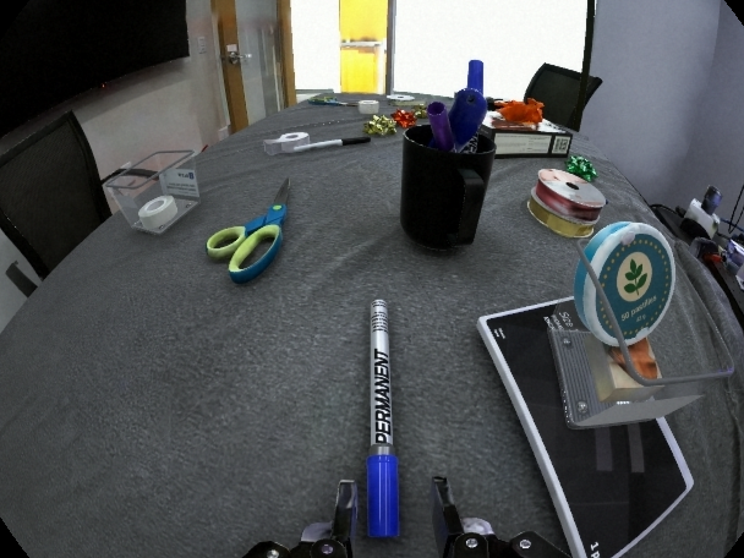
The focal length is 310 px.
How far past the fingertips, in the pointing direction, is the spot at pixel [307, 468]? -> Around 0.030 m
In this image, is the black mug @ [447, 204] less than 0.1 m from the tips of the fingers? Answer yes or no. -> No
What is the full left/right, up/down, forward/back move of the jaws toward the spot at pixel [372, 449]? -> 0.011 m to the left, 0.008 m up, 0.029 m forward
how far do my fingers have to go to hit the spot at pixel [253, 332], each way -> 0.103 m to the left, 0.056 m up, 0.102 m forward
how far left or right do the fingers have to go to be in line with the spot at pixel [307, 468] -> 0.048 m to the left
